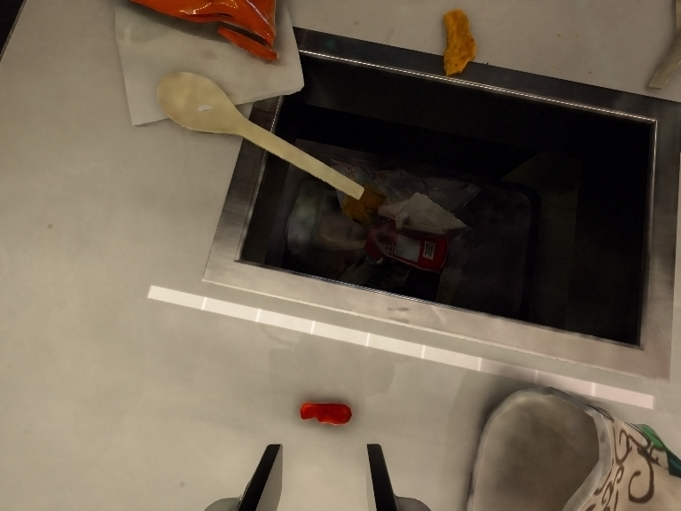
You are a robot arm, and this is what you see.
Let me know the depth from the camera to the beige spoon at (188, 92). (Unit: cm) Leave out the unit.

17

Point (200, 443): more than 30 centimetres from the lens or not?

Nope.

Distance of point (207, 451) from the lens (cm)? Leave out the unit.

14

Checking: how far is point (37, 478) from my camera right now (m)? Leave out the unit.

0.14

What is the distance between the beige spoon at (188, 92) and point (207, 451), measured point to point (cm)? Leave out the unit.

22

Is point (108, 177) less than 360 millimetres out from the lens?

Yep.

